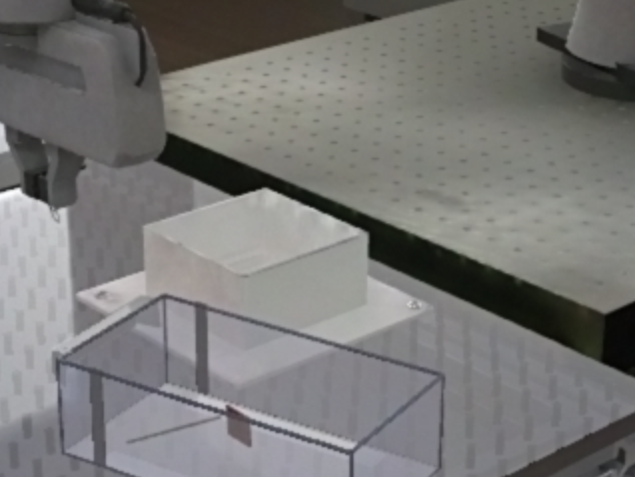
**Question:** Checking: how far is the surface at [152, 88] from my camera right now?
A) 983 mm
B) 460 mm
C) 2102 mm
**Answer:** A

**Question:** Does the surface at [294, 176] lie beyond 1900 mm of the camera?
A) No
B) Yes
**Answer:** A

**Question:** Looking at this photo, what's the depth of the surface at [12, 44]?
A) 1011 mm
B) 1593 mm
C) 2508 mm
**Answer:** A

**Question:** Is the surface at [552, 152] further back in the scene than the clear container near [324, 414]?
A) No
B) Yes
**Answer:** B

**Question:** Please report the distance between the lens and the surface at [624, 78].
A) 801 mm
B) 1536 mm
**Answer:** B

